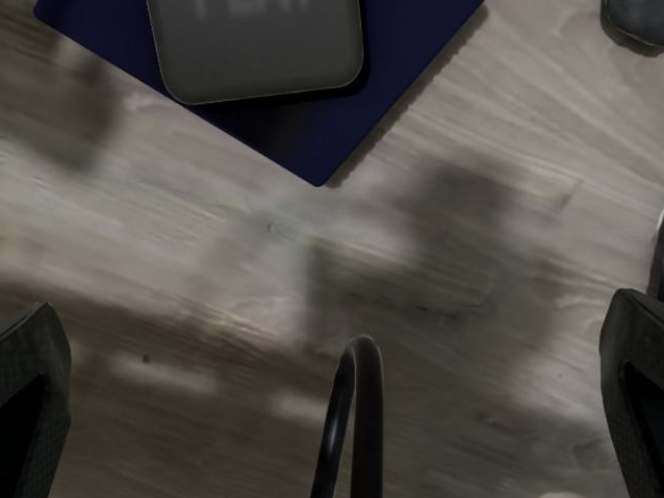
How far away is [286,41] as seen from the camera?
23.2cm

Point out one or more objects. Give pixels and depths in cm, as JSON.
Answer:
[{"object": "dark rounded disc", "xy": [663, 10], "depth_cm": 27.1}]

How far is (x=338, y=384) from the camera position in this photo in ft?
1.250

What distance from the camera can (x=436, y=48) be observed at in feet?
0.854

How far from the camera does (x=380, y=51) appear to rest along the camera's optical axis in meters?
0.261

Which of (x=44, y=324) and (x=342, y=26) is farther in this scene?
(x=342, y=26)

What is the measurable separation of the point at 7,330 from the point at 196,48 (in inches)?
6.88

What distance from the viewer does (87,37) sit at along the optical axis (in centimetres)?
25.9

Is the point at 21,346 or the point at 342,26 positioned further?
the point at 342,26

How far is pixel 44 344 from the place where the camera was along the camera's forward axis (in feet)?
0.310

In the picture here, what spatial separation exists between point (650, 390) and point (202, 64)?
20.5 cm

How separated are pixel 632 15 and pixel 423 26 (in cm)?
10.8

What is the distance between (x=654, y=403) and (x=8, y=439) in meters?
0.102

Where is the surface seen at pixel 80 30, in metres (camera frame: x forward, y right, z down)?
(0.257, -0.116, -0.101)

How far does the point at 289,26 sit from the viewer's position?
9.04 inches

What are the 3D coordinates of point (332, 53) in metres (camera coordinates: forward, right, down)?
(0.234, 0.000, -0.082)

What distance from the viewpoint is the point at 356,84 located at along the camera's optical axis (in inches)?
10.54
